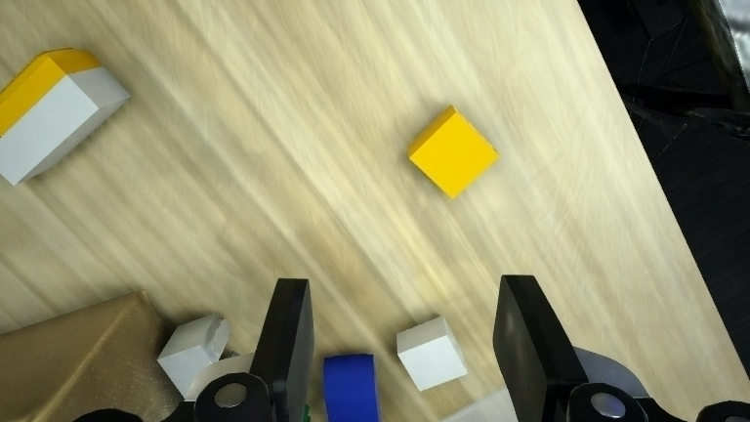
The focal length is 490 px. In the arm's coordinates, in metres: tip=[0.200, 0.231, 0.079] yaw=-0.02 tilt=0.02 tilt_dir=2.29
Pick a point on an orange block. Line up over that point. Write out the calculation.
Orange block: at (448, 137)
Where the gripper would land: (392, 148)
Offset right in the picture ≈ 0.027 m
Offset up in the picture ≈ 0.013 m
Picture right, in the arm's axes = (cos(yaw), sin(yaw)) = (cos(-0.02), sin(-0.02)) = (1.000, -0.020)
Picture up, in the arm's axes = (-sin(yaw), cos(yaw)) = (0.020, 1.000)
Move = offset right * picture right + offset up * picture up = 0.027 * (1.000, -0.020) + 0.013 * (0.020, 1.000) = (0.027, 0.012) m
New position = tip + move = (0.200, 0.231) + (0.027, 0.012) = (0.227, 0.243) m
Length of the move = sqrt(0.027^2 + 0.012^2) = 0.030 m
Lined up before the move (within 0.02 m)? 0.030 >= 0.02, so no
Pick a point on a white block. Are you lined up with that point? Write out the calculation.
White block: at (430, 357)
Where the gripper would land: (392, 148)
Offset right in the picture ≈ 0.023 m
Offset up in the picture ≈ -0.121 m
Picture right, in the arm's axes = (cos(yaw), sin(yaw)) = (cos(-0.02), sin(-0.02)) = (1.000, -0.020)
Picture up, in the arm's axes = (-sin(yaw), cos(yaw)) = (0.020, 1.000)
Move = offset right * picture right + offset up * picture up = 0.023 * (1.000, -0.020) + (-0.121) * (0.020, 1.000) = (0.021, -0.121) m
New position = tip + move = (0.200, 0.231) + (0.021, -0.121) = (0.221, 0.110) m
Length of the move = sqrt(0.021^2 + (-0.121)^2) = 0.123 m
Lined up (within 0.02 m)? 0.123 >= 0.02, so no
